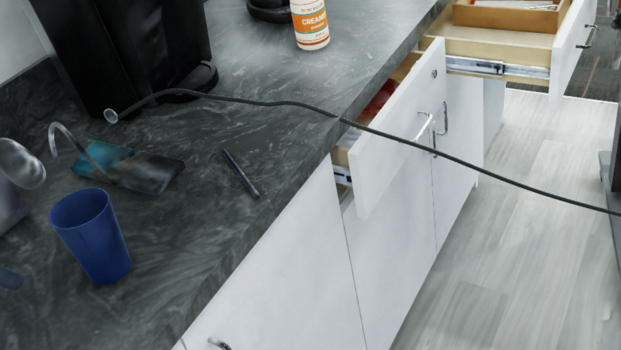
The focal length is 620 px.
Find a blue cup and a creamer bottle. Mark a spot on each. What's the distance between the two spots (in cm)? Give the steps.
Blue cup: pixel (99, 225), depth ≈ 79.4 cm
Creamer bottle: pixel (306, 1), depth ≈ 124.0 cm
Gap across the image ≈ 47.2 cm
Depth gap = 124.0 - 79.4 = 44.6 cm
Distance = sqrt(gap across the image^2 + depth gap^2) = sqrt(47.2^2 + 44.6^2) = 64.9 cm
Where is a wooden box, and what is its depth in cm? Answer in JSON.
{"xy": [467, 14], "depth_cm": 157.3}
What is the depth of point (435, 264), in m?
1.91
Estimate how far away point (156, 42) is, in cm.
115.7
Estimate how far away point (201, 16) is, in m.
1.27
